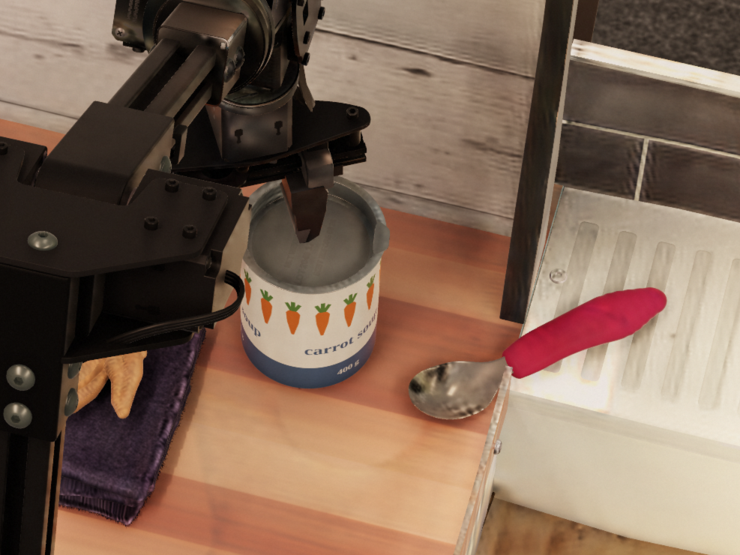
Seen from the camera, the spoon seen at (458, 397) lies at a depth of 143 cm.
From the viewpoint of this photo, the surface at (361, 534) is 139 cm away.
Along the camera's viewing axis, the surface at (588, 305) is 144 cm out.
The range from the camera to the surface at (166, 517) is 139 cm.
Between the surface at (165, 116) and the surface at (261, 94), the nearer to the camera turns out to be the surface at (165, 116).
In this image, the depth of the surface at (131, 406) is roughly 140 cm.
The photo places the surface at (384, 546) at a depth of 138 cm.
